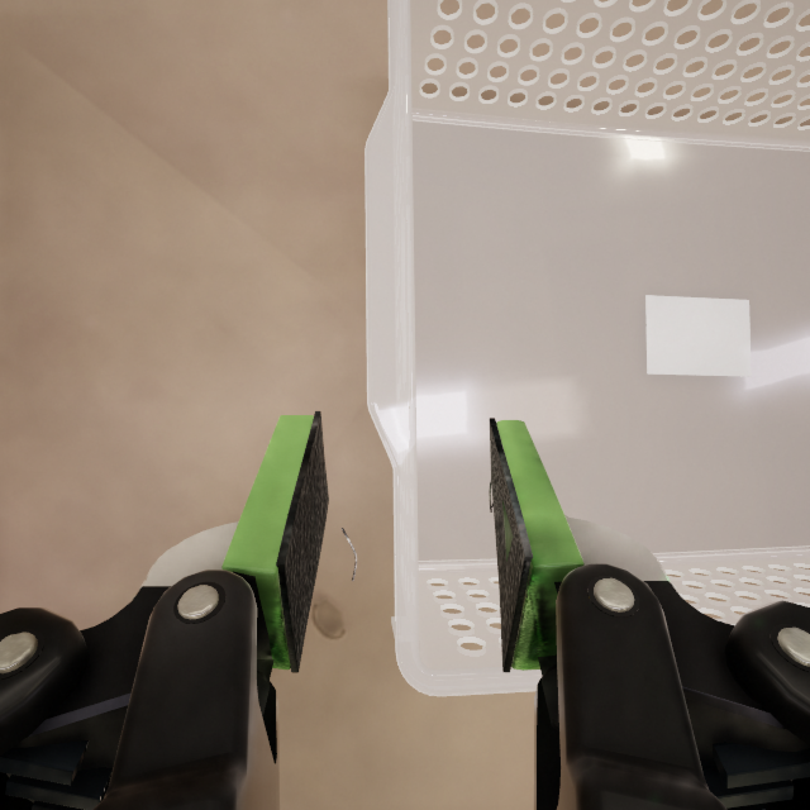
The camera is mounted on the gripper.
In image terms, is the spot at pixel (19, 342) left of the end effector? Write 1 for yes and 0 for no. 1
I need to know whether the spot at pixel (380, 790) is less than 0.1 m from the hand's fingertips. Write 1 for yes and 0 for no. 0
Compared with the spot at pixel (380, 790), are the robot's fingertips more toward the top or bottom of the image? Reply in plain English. The robot's fingertips are nearer the top of the image than the spot at pixel (380, 790).
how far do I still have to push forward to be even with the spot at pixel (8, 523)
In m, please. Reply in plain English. The along-axis distance from the fingertips to the spot at pixel (8, 523) works out to 0.054 m.
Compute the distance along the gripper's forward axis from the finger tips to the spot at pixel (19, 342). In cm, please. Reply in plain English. Measured along the approach axis, the fingertips are short of the spot at pixel (19, 342) by 9.2 cm.
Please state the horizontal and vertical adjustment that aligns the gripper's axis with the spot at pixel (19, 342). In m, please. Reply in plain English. The alignment correction needed for the spot at pixel (19, 342) in the gripper's frame is 0.143 m to the left and 0.016 m down.
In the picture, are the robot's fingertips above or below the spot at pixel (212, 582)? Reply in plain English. In the picture, the robot's fingertips are above the spot at pixel (212, 582).
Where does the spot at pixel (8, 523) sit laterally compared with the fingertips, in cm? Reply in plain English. The side offset from the fingertips to the spot at pixel (8, 523) works out to 14.5 cm to the left.
